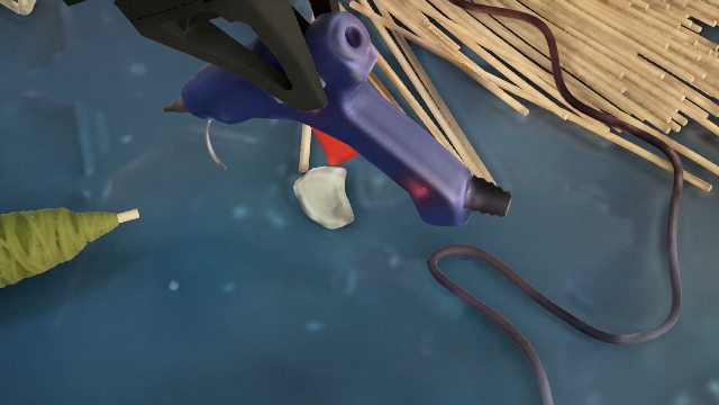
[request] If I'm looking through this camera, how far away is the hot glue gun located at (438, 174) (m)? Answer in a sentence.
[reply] In this image, the depth of the hot glue gun located at (438, 174) is roughly 0.581m.
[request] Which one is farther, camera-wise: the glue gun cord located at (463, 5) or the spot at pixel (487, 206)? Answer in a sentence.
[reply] Comparing how far the glue gun cord located at (463, 5) and the spot at pixel (487, 206) are from the camera, the farther is the glue gun cord located at (463, 5).
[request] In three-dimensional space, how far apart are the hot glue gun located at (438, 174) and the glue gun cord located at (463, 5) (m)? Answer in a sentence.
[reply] The vector from the hot glue gun located at (438, 174) to the glue gun cord located at (463, 5) has a length of 0.188m.
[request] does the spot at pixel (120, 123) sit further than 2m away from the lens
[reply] No
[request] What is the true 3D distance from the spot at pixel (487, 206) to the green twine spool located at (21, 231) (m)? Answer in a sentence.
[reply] As the crow flies, the spot at pixel (487, 206) to the green twine spool located at (21, 231) is 0.210m.
